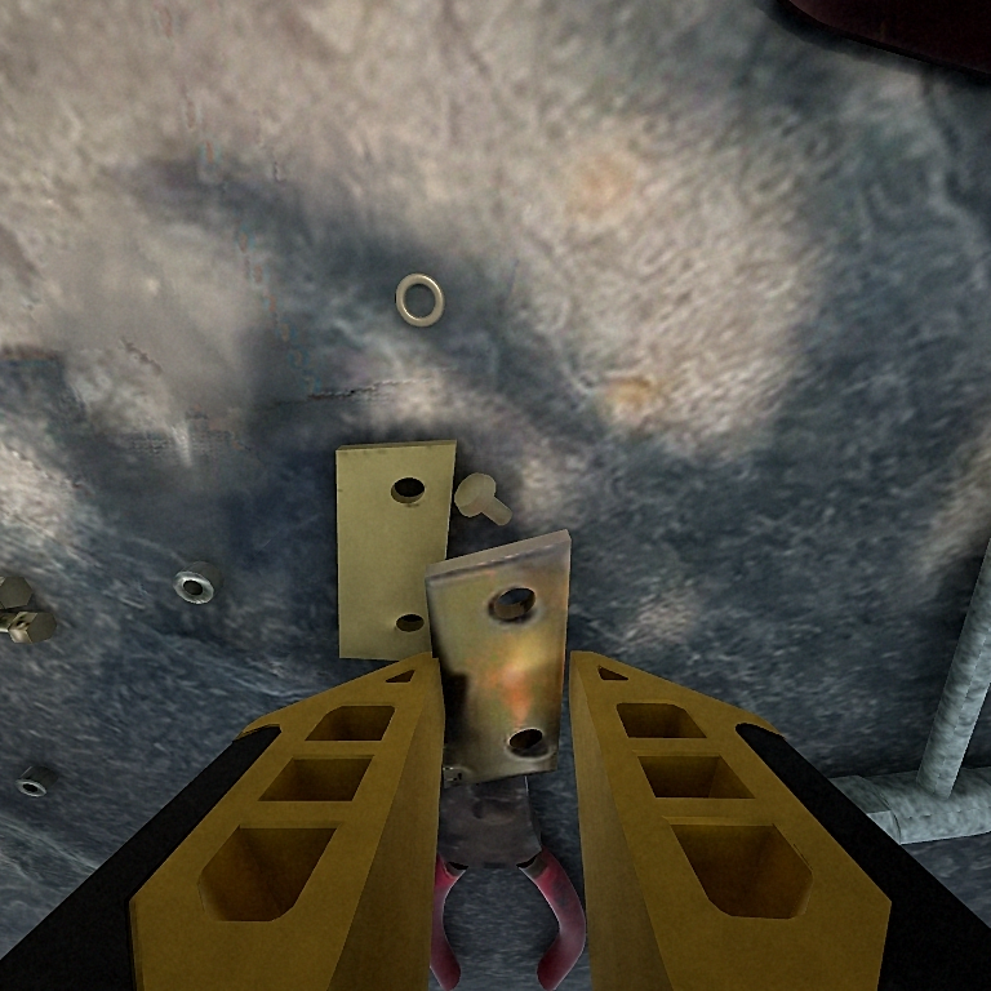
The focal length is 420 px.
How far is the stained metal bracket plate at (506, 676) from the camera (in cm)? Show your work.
True size ≈ 2.5 cm
Edge pixels: (440, 665), (564, 653)
Apparent size = √((564 - 440)² + (665 - 653)²) = 125 px
Depth = focal length · true size / apparent size = 420 · 2.5 / 125 = 8.4 cm
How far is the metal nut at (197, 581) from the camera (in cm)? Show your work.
True size ≈ 1.2 cm
Edge pixels: (182, 597), (214, 565)
Apparent size = √((214 - 182)² + (597 - 565)²) = 45 px
Depth = focal length · true size / apparent size = 420 · 1.2 / 45 = 11.2 cm
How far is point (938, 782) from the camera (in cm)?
12.9
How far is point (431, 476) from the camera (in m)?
0.098
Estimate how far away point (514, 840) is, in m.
0.155
